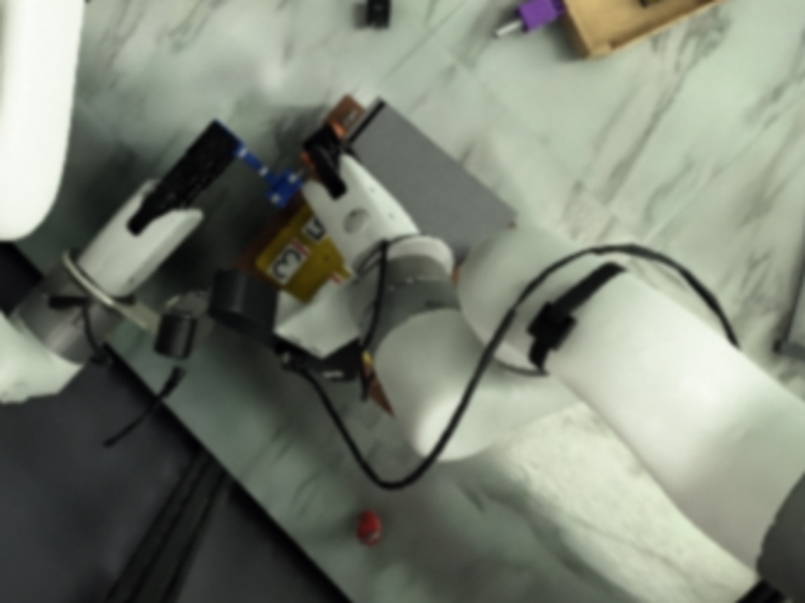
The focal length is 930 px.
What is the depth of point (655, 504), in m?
0.927
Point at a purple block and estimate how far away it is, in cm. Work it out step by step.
Position in the image: (541, 10)
Endpoints: (494, 33), (558, 1)
Span in the image = √((558 − 494)² + (33 − 1)²) = 72 px
Real span ≈ 6.9 cm
Depth = focal length × real span / span in the image = 930 × 6.9 / 72 = 89.1 cm
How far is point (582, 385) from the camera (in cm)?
49.5
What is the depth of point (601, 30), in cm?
93.6
